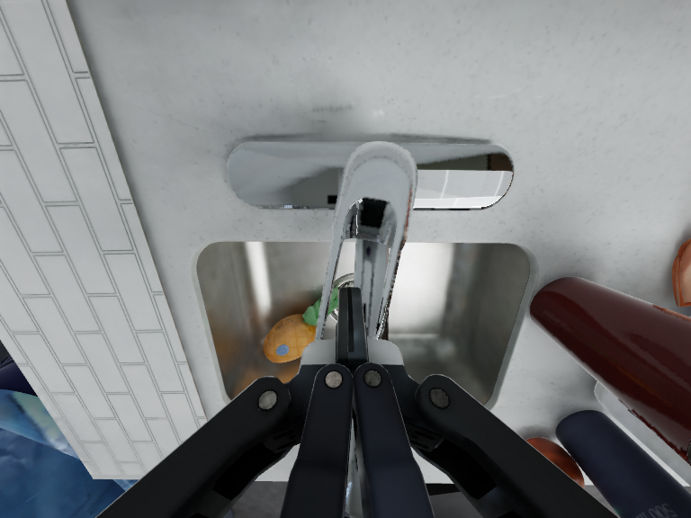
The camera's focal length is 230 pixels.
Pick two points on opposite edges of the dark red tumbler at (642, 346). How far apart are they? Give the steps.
Real span ≈ 7.5 cm
Opposite edges: (605, 388), (674, 312)
Apparent span = sqrt((674 - 605)^2 + (388 - 312)^2) = 103 px
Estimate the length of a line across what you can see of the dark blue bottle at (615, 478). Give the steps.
Real span ≈ 7.3 cm
Opposite edges: (601, 495), (643, 449)
Apparent span = sqrt((643 - 601)^2 + (495 - 449)^2) = 62 px
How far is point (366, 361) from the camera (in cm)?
7.6
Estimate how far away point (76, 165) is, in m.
0.206
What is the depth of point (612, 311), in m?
0.188
